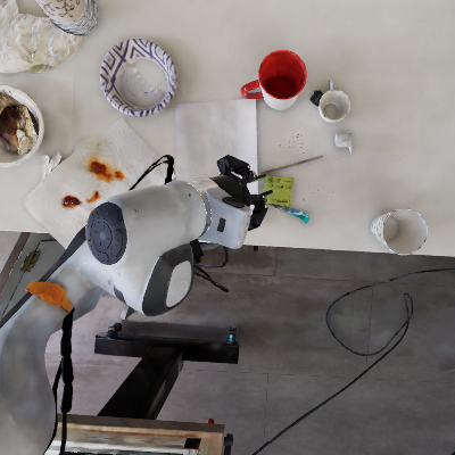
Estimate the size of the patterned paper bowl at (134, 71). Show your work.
Real span ~ 15.3 cm
Opposite edges: (138, 38), (138, 117)
Span in pixels = 117 - 38 = 79 px
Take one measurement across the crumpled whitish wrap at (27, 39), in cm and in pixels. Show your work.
Real span ~ 12.6 cm
Opposite edges: (10, 72), (39, 17)
Span in pixels = sqrt((39 - 10)**2 + (72 - 17)**2) = 62 px
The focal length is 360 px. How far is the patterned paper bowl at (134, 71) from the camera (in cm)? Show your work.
Depth = focal length * real span / span in pixels = 360 * 15.3 / 79 = 69.7 cm
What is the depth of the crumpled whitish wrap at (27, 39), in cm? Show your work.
Depth = focal length * real span / span in pixels = 360 * 12.6 / 62 = 73.2 cm
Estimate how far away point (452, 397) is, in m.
1.732
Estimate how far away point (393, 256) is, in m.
1.680
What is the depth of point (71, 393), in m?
0.460
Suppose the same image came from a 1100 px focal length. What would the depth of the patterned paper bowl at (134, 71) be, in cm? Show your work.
Depth = focal length * real span / span in pixels = 1100 * 15.3 / 79 = 213.0 cm
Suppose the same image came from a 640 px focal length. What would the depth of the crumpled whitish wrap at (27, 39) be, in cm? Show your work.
Depth = focal length * real span / span in pixels = 640 * 12.6 / 62 = 130.1 cm
